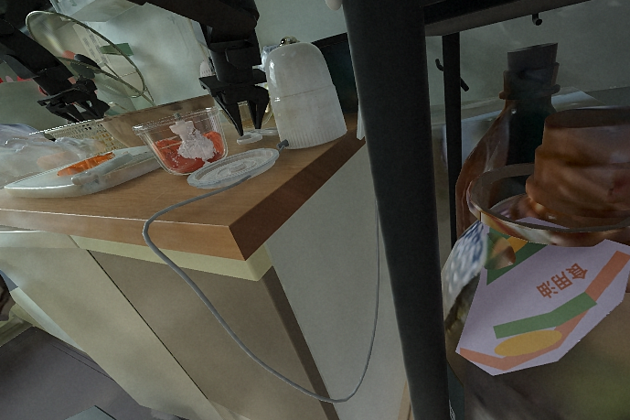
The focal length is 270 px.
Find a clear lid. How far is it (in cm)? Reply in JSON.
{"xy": [207, 175], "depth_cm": 31.8}
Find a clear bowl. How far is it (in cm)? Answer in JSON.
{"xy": [193, 132], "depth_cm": 32.2}
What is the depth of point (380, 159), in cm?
11.5
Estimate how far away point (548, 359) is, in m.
0.115
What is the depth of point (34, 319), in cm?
107.9
